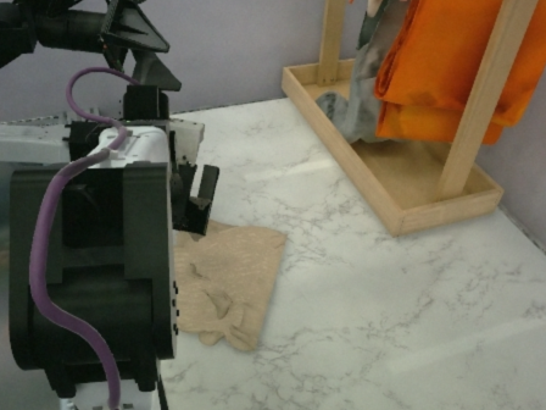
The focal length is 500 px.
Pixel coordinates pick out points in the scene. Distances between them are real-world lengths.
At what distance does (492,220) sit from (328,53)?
22.44 inches

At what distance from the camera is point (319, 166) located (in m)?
1.06

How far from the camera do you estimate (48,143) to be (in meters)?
0.82

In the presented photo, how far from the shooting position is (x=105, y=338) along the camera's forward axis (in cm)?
28.8

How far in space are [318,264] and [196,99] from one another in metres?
0.61

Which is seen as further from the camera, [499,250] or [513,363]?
[499,250]

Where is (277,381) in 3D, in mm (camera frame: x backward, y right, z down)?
(-691, 6, 247)

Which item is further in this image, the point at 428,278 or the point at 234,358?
the point at 428,278

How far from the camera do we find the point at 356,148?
1108 mm

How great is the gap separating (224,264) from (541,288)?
1.772 ft

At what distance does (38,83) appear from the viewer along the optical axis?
109.0cm

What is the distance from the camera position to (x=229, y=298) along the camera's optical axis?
776 millimetres

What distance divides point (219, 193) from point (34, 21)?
430 mm

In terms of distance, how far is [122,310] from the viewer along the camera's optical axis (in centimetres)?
28.8

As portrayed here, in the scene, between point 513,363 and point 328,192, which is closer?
point 513,363

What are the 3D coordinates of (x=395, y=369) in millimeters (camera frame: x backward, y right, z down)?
(-716, 177, 237)

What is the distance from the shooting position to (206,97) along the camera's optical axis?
126.3cm
